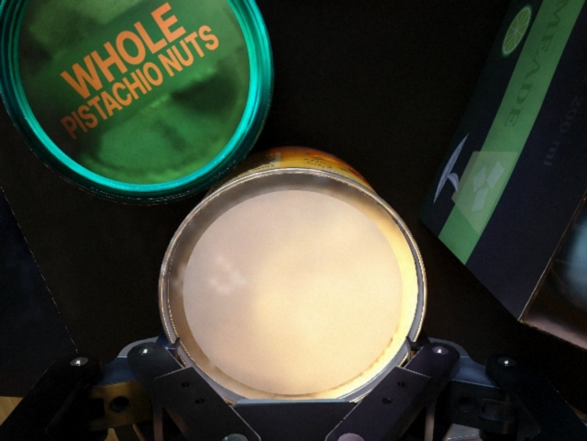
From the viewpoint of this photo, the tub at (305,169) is 15.3 cm away.
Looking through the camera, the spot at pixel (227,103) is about 16.4 cm away.
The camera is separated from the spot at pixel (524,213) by 14.8 cm.
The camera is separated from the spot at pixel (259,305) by 16.7 cm.
